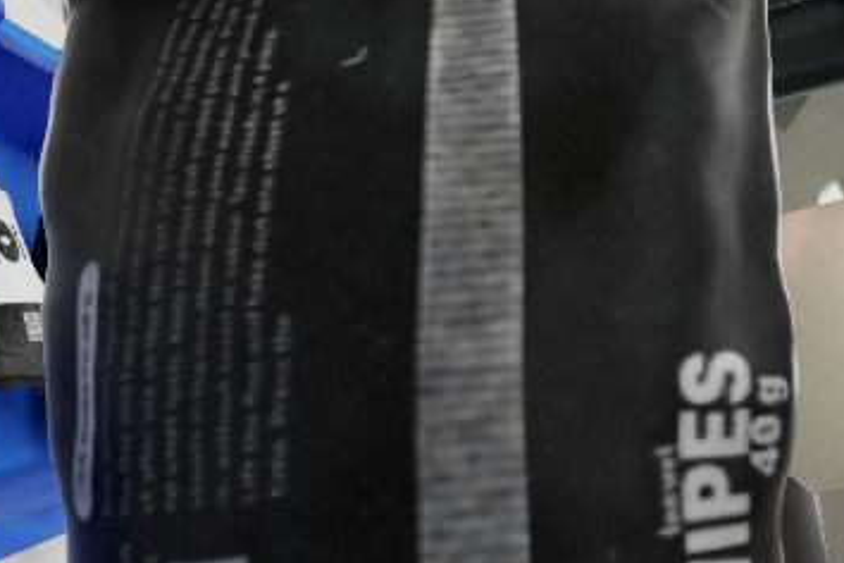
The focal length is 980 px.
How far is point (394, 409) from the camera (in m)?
0.077
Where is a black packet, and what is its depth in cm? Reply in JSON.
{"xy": [423, 380], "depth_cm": 7.8}
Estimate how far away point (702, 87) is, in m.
0.085
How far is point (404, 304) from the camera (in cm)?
8.0
